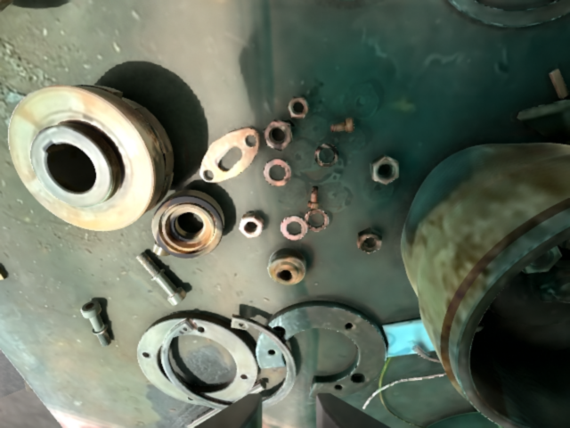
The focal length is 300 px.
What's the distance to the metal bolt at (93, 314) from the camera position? 18.2 cm.
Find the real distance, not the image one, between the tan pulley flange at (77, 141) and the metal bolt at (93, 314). 12.3 cm.
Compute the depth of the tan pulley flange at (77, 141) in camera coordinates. 10.7 cm.
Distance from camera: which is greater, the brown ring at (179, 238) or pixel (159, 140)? The brown ring at (179, 238).
